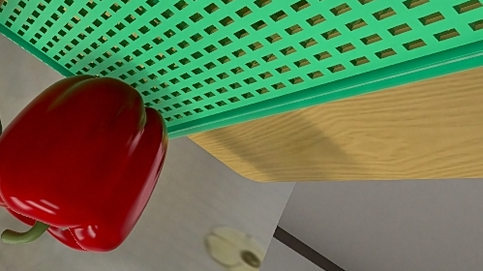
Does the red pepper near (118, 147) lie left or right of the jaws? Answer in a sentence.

The side of the gripper that the red pepper near (118, 147) is on is the left.

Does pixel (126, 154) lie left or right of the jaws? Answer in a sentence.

The side of the gripper that pixel (126, 154) is on is the left.

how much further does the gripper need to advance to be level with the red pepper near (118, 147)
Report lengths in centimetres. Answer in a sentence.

Projected onto the approach axis, the distance from the fingertips to the red pepper near (118, 147) comes to 14 centimetres.

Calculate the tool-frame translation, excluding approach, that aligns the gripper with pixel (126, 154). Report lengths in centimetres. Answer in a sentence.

To line the gripper up with pixel (126, 154) in its own frame, it should move 7 centimetres to the left and 10 centimetres down.

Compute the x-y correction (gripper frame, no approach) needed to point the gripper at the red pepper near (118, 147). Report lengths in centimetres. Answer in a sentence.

The sideways and vertical offset from the gripper's axis to the red pepper near (118, 147) is 7 centimetres to the left and 9 centimetres down.

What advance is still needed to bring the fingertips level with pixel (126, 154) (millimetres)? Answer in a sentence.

The gripper's remaining advance to be level with pixel (126, 154) is 138 millimetres.

